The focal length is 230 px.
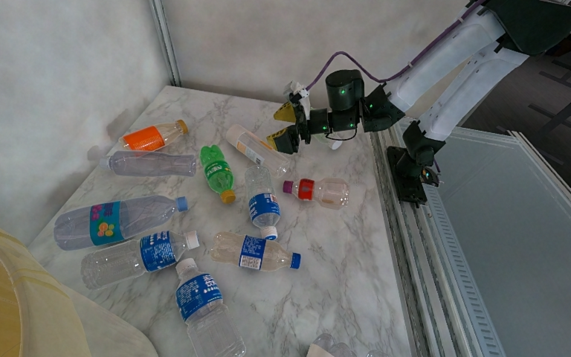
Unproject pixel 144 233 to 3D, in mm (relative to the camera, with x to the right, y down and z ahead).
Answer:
(-283, 111, 462)

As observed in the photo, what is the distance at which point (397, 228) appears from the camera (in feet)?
1.853

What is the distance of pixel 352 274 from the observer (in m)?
0.462

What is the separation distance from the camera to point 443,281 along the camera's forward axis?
47.4 cm

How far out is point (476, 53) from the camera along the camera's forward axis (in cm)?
42.1

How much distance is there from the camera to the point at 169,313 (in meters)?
0.383

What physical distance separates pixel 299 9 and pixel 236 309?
763 millimetres

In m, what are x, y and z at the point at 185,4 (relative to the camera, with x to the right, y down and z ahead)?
(-0.292, -0.509, 0.673)

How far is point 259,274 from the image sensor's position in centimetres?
44.0

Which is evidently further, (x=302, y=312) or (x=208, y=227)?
(x=208, y=227)

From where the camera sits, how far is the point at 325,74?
790 millimetres

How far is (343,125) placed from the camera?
50.4cm

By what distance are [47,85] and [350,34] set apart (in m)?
0.733

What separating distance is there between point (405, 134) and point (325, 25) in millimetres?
400

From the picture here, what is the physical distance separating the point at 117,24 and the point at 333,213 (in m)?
0.688

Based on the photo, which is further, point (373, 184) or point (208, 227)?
point (373, 184)

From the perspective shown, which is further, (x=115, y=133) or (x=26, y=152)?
(x=115, y=133)
